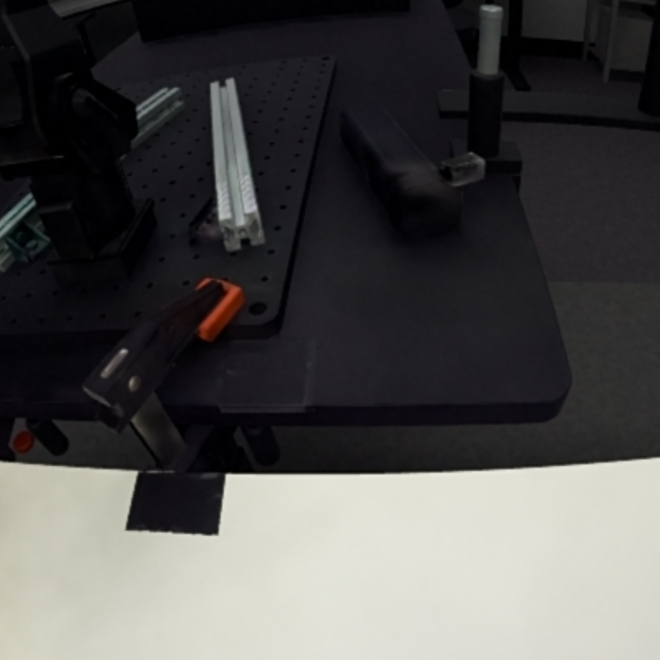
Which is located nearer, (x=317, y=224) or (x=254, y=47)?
(x=317, y=224)

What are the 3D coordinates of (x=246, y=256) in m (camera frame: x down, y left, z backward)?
(-0.047, 0.053, -0.337)

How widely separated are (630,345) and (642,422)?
24.4 cm

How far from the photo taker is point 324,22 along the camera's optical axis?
77.1 cm

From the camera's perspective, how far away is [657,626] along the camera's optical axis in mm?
176

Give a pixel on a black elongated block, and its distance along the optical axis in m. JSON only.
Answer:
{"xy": [368, 126], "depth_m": 0.400}

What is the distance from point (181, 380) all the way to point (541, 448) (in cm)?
99.6

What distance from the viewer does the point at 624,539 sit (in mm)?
207

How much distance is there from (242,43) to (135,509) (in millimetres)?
713

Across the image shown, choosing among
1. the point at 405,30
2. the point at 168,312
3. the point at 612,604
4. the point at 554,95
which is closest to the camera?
the point at 612,604

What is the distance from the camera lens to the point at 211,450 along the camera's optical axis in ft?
1.06

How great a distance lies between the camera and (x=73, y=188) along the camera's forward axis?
28.7 centimetres

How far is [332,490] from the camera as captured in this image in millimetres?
247

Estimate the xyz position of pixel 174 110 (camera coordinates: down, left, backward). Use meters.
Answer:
(-0.231, 0.164, -0.519)

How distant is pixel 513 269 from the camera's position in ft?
1.05

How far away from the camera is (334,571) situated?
8.59 inches

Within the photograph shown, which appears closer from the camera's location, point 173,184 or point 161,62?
point 173,184

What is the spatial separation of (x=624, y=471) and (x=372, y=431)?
96.3cm
